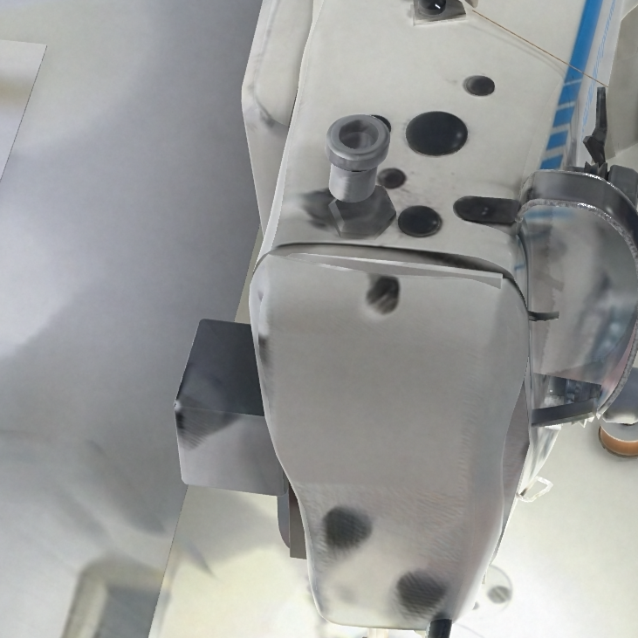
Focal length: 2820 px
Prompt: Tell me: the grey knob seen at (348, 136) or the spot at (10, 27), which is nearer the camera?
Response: the grey knob seen at (348, 136)

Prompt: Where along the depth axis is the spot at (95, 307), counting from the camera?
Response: roughly 103.9cm

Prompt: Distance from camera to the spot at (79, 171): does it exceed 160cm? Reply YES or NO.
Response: NO

